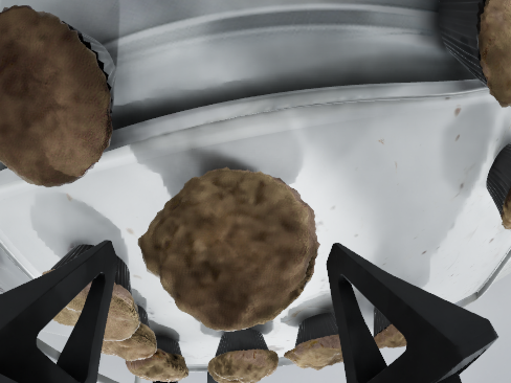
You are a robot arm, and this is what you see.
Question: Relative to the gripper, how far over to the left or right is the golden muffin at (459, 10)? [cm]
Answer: 10.6 right

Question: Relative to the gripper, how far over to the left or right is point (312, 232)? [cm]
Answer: 4.2 right

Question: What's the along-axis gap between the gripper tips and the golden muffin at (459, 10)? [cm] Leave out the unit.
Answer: 1.2

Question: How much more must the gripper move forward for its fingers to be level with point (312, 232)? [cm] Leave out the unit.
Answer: 0.8

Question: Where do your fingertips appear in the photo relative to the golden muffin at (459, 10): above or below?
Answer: below

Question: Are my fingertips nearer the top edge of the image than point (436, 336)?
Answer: yes

